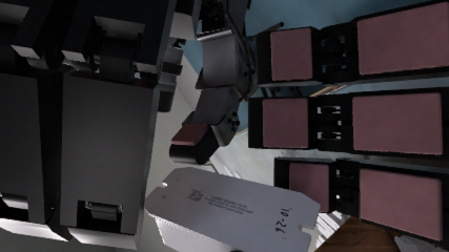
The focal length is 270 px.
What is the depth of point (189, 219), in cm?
12.6
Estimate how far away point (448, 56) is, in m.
0.097
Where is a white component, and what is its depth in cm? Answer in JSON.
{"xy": [233, 215], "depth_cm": 12.3}
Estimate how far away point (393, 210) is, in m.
0.114
